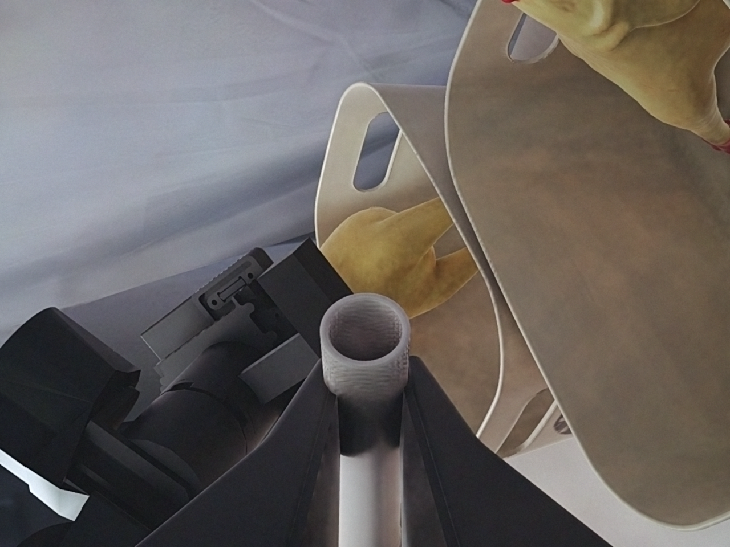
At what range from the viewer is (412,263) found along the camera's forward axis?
54.1 centimetres

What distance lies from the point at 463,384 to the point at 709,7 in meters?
0.34

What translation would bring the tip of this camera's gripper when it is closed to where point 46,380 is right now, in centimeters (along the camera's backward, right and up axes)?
(-25.8, -14.5, -3.1)

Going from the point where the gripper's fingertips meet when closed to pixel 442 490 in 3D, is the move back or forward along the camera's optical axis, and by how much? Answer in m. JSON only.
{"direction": "back", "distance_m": 0.039}

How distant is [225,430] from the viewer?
15.90 inches

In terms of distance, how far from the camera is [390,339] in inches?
4.20

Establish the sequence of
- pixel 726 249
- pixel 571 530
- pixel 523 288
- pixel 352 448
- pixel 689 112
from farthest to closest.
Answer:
pixel 726 249 > pixel 523 288 > pixel 689 112 > pixel 352 448 > pixel 571 530

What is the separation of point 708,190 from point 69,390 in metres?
0.35

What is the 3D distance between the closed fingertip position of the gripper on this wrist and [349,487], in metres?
0.02

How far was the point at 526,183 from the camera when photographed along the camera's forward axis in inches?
17.63

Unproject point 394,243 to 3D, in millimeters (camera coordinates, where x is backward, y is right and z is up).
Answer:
(-531, 19, 19)

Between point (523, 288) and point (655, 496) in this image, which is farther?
point (523, 288)

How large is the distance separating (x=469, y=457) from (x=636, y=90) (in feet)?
0.94

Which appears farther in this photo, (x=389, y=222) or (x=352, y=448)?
(x=389, y=222)

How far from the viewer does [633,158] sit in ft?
1.55

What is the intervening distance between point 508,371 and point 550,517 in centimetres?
35.4

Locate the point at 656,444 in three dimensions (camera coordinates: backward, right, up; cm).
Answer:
(-37.3, 13.0, -7.6)

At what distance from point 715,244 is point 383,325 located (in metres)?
0.39

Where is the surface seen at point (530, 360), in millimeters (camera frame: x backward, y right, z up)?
(-429, 85, -45)

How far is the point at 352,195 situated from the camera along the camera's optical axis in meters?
0.64

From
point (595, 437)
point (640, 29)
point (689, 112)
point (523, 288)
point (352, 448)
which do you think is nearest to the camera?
point (352, 448)

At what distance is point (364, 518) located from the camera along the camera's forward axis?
0.446ft

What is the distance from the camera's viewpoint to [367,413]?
105mm

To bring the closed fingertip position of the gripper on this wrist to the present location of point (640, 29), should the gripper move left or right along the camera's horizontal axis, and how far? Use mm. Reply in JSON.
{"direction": "right", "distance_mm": 97}

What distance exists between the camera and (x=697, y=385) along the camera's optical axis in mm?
396

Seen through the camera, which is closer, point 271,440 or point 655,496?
point 271,440
